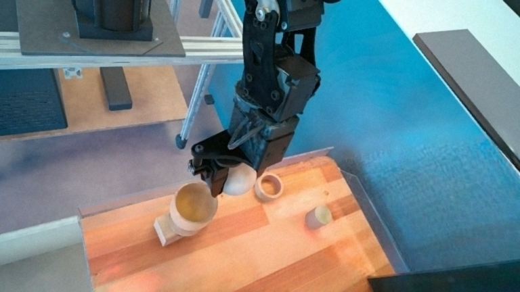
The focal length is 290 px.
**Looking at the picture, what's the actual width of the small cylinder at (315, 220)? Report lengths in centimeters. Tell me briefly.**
Around 2.8 cm across.

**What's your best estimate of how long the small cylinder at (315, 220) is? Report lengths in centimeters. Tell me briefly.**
Around 4.0 cm long.

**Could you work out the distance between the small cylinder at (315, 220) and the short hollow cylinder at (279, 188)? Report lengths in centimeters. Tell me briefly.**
It comes to 6.9 cm.

